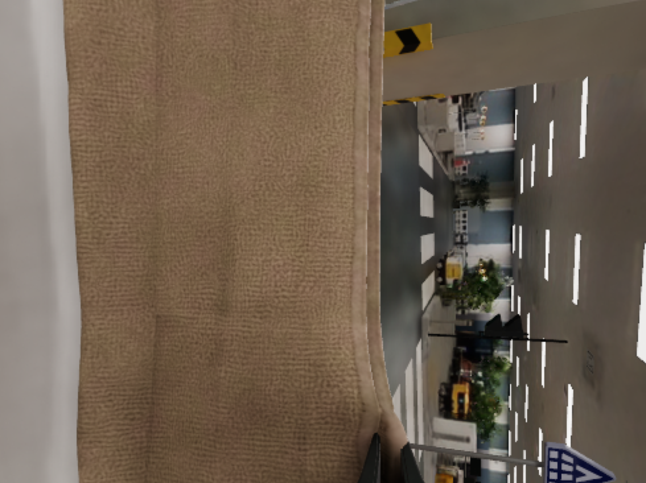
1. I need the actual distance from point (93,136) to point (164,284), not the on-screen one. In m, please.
Somewhere around 0.084m.
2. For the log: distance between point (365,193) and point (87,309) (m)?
Estimated: 0.162m.
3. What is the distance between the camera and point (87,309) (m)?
Roughly 0.204m from the viewpoint.
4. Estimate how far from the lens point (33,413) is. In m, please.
It's 0.196m away.
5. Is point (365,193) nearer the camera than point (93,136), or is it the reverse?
Point (365,193).
